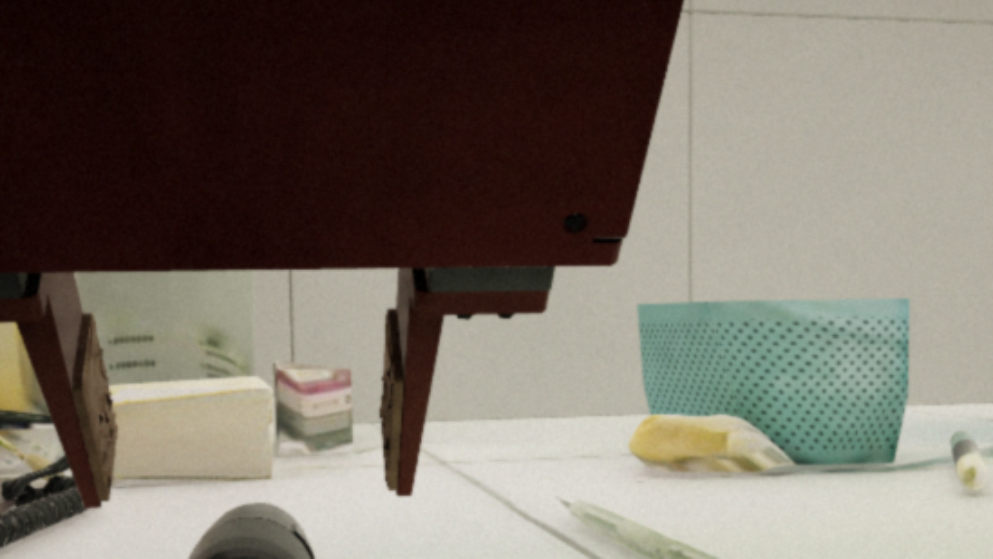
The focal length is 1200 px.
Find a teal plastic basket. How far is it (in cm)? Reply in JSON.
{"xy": [832, 380], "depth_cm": 57.6}
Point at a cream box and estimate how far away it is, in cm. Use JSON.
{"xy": [181, 429], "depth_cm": 55.5}
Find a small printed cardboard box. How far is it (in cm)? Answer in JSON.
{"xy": [306, 388], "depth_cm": 65.3}
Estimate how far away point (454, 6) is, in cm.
17.6
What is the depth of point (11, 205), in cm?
19.5
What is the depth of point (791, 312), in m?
0.592
